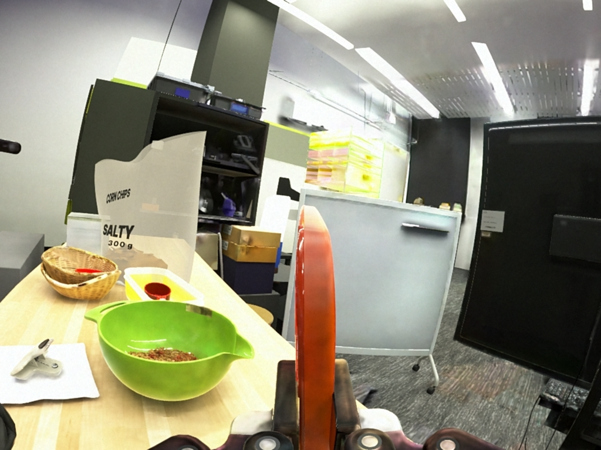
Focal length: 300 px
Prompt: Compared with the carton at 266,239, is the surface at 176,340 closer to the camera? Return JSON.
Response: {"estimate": true}

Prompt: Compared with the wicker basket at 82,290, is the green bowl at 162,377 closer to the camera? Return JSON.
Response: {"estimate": true}

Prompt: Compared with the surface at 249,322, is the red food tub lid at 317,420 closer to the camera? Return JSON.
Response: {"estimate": true}

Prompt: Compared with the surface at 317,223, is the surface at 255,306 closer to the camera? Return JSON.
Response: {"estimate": false}

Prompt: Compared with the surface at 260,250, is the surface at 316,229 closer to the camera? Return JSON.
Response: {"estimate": true}

